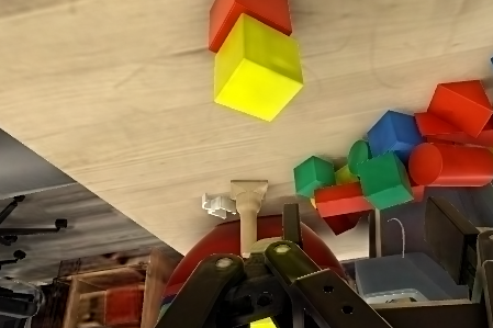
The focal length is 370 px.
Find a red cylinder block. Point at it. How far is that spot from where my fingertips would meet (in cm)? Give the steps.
Where the fingertips would meet: pixel (360, 215), depth ~ 17.0 cm
Red cylinder block: pixel (435, 172), depth ~ 24.7 cm
Ahead = object depth - fingertip depth = 24.7 - 17.0 = 7.7 cm
Right of the fingertips ~ 6.5 cm
Down from the fingertips ~ -2.3 cm
Total distance = sqrt(ahead**2 + right**2 + down**2) = sqrt(7.7**2 + 6.5**2 + (-2.3)**2) = 10.3 cm
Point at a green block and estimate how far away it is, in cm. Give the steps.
Pixel: (387, 171)
Edge pixels: (376, 157), (392, 206)
Span in pixels = sqrt((392 - 376)**2 + (206 - 157)**2) = 52 px
Real span ~ 4.0 cm
Distance from the camera = focal length * real span / span in pixels = 370 * 4.0 / 52 = 28.5 cm
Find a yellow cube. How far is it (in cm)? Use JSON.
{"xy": [243, 82], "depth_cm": 15.5}
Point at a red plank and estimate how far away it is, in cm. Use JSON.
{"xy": [348, 195], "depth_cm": 29.8}
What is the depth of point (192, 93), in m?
0.239
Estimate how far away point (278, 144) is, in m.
0.297
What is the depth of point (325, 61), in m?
0.227
